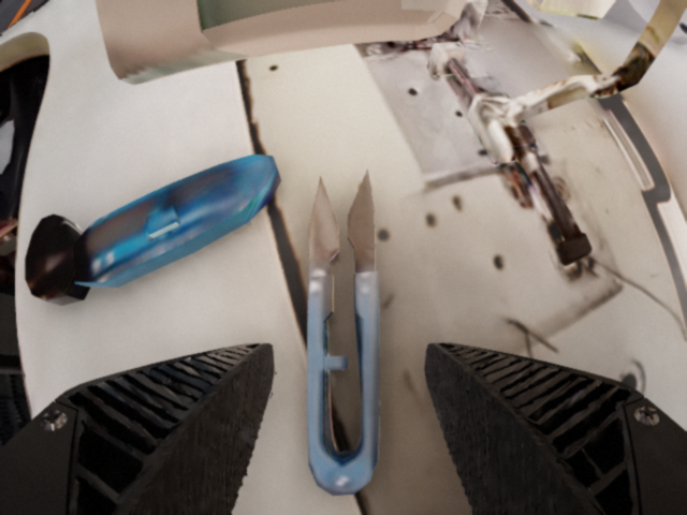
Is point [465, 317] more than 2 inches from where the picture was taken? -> Yes
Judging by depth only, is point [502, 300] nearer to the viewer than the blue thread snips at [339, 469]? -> No
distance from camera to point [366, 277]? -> 4.0 inches
